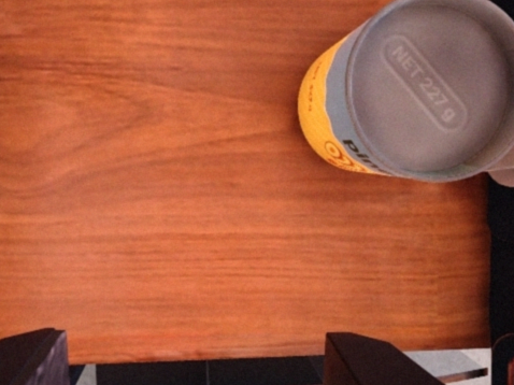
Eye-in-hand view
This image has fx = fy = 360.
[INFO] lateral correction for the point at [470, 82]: 9.6 centimetres to the right
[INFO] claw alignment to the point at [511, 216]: 14.0 centimetres to the right / 0.5 centimetres up
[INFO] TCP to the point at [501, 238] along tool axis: 9.2 centimetres
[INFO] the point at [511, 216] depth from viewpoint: 16.2 centimetres
